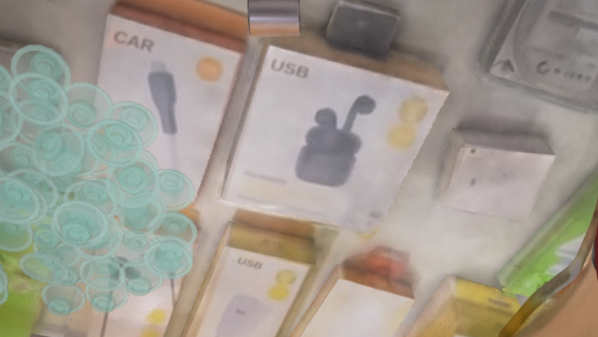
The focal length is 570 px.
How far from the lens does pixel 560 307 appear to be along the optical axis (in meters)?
0.183

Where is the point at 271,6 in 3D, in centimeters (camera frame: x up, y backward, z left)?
(3.6, -12.7, 0.6)

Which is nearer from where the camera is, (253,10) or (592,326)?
(253,10)

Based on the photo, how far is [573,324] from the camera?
7.37 inches

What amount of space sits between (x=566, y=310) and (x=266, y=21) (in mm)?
134

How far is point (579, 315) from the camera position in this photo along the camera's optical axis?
0.185 m

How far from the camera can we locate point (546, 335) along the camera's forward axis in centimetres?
19.0

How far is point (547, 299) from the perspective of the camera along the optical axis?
0.593ft

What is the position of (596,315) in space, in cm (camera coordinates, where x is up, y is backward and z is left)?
(-4.7, -18.5, -9.6)

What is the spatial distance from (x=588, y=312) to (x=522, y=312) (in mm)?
20

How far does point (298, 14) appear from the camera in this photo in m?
0.127

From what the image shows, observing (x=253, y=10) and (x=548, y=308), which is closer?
(x=253, y=10)

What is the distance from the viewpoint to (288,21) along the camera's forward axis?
0.128 m

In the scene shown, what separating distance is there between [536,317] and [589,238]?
3.2 centimetres

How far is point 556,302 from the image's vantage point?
0.181m
